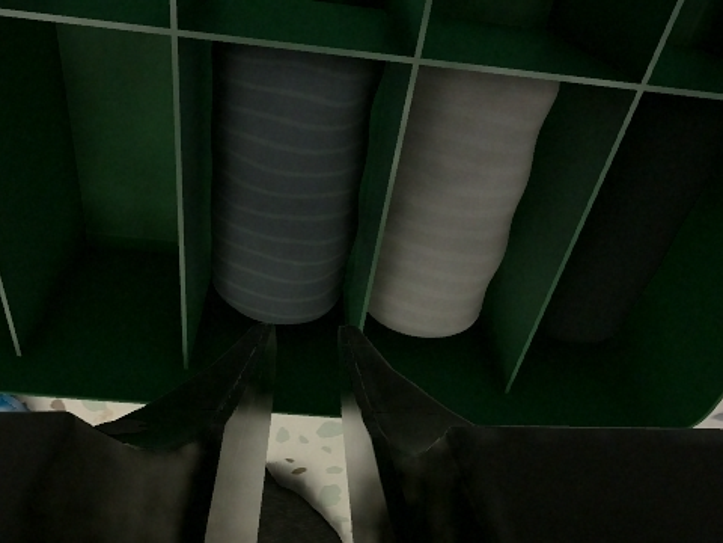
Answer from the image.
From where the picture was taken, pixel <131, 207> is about 24 centimetres away.
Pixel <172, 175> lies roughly 12 centimetres from the fingertips.
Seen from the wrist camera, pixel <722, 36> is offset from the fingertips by 14 centimetres to the right.
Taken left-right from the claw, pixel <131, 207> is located 8 centimetres to the left.
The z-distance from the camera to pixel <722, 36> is 19 centimetres.
